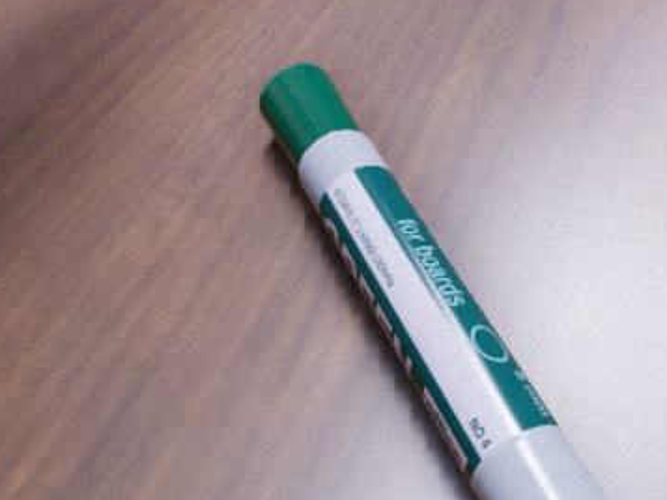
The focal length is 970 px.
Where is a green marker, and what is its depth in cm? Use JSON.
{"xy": [385, 232], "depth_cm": 18.3}
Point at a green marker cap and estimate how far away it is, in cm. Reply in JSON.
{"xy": [307, 101], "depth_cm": 21.1}
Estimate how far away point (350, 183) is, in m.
0.193
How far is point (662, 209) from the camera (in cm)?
19.8
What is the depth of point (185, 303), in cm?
20.1
